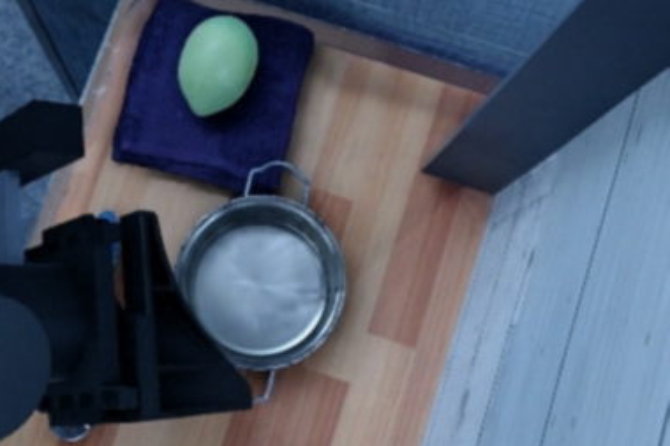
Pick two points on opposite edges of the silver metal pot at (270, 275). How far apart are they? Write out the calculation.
Physical size ~ 9.8 cm
Opposite edges: (223, 204), (317, 347)
Apparent size = sqrt((317 - 223)**2 + (347 - 204)**2) = 171 px
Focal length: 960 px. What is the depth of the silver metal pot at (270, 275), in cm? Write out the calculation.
Distance from the camera = focal length * physical size / apparent size = 960 * 9.8 / 171 = 55.0 cm
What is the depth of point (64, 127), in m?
0.444
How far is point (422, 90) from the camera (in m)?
0.599
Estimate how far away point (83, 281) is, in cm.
45.5
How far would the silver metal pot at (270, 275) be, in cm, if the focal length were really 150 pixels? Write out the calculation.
Distance from the camera = focal length * physical size / apparent size = 150 * 9.8 / 171 = 8.6 cm
